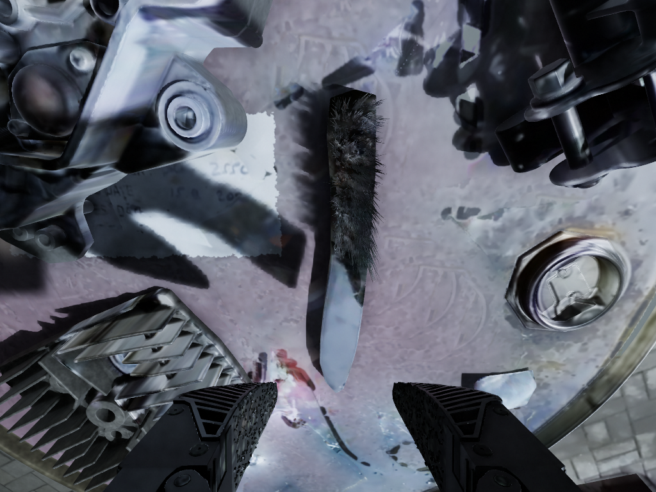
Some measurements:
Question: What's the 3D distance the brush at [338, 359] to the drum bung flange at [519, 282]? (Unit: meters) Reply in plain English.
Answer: It comes to 0.138 meters.

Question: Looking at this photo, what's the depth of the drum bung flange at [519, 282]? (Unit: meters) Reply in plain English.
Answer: The drum bung flange at [519, 282] sits about 0.222 meters away.

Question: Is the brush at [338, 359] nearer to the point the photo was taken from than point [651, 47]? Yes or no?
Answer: No

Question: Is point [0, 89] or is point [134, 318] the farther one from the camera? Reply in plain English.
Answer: It's point [134, 318].

